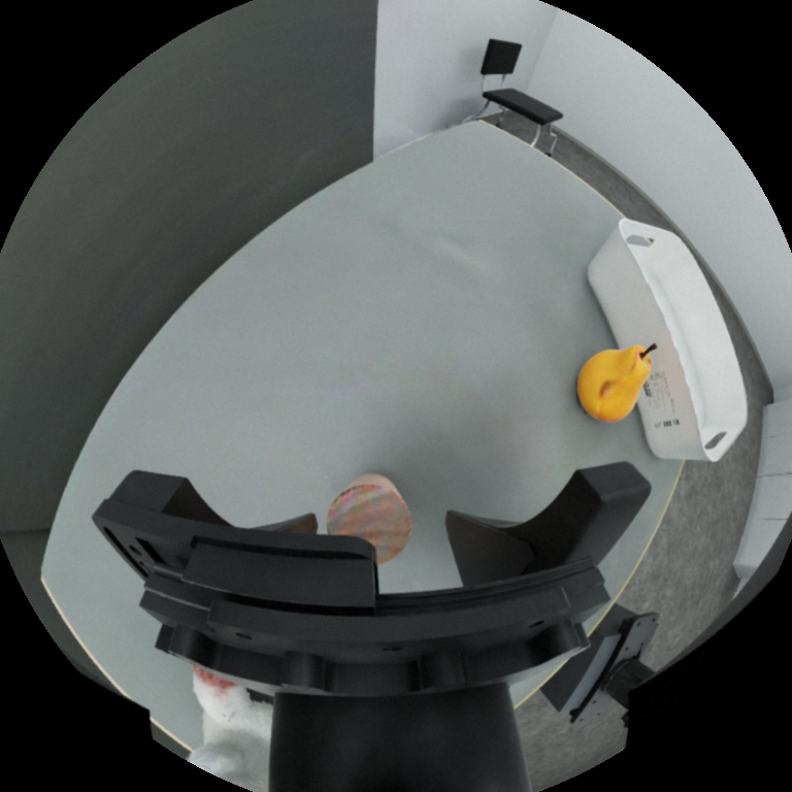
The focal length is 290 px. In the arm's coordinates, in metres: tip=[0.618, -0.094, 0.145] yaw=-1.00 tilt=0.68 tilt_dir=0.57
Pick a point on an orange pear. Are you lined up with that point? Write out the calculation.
Orange pear: at (624, 373)
Spot straight below the gripper: (379, 499)
Offset right in the image ≈ 0.208 m
Offset up in the image ≈ 0.091 m
Image right, in the arm's axes = (cos(yaw), sin(yaw)) = (cos(-1.00), sin(-1.00)) = (0.540, -0.841)
Image up, in the arm's axes = (-sin(yaw), cos(yaw)) = (0.841, 0.540)
Move = offset right * image right + offset up * image up = 0.208 * (0.540, -0.841) + 0.091 * (0.841, 0.540) = (0.189, -0.126) m
New position = tip + move = (0.618, -0.094) + (0.189, -0.126) = (0.807, -0.220) m
Distance to move = sqrt(0.189^2 + (-0.126)^2) = 0.227 m
Lined up (within 0.02 m)? 0.227 >= 0.02, so no
